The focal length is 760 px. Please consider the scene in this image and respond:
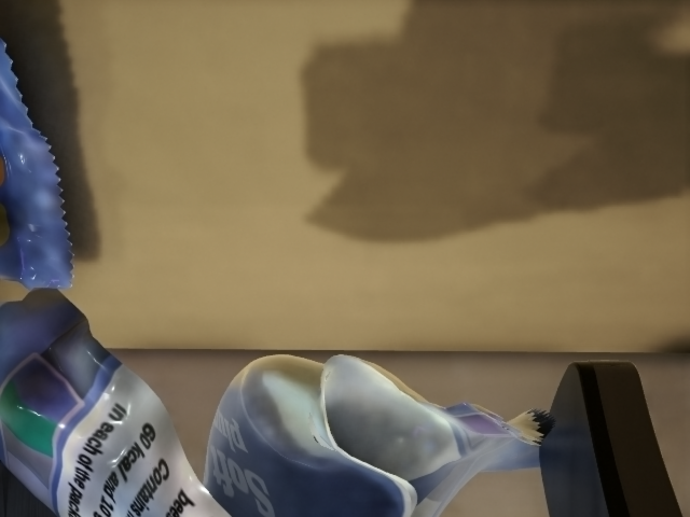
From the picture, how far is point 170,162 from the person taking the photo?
0.14m

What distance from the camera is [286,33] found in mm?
126

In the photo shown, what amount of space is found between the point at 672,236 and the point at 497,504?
0.07 m

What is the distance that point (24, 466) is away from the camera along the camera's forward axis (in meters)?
0.07

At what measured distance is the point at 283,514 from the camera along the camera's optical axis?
0.221ft

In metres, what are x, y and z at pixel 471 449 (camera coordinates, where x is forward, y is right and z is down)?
(0.067, 0.011, 0.017)

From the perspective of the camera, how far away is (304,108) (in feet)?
0.45

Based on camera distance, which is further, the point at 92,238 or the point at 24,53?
the point at 92,238

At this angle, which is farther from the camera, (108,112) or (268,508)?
(108,112)

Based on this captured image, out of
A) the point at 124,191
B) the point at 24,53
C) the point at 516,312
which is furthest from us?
the point at 516,312

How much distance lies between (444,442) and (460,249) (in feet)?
0.33

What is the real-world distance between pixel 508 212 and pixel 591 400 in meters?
0.08

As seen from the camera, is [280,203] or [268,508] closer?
[268,508]

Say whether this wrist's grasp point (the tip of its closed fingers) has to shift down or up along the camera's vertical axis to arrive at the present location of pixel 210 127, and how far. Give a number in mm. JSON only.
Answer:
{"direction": "up", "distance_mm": 37}

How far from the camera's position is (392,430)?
65 mm

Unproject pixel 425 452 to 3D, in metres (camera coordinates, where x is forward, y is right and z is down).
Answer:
(0.066, 0.007, 0.017)

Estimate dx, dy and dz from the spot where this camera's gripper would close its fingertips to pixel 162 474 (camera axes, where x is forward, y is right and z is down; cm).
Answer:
(-4.3, -0.9, 0.3)

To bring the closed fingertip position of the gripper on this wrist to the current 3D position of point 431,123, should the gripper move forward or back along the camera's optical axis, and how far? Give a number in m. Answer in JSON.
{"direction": "forward", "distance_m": 0.039}

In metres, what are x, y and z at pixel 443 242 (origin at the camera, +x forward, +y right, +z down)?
(0.160, 0.021, -0.003)

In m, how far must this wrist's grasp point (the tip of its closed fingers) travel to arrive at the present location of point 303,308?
0.08

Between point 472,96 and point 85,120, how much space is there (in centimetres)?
7.0

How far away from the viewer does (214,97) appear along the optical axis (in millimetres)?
135

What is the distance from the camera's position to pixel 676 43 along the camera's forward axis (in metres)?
0.13

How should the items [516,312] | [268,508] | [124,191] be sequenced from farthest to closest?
[516,312] > [124,191] > [268,508]

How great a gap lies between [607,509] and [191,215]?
4.09 inches

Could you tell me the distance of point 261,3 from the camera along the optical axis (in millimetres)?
122
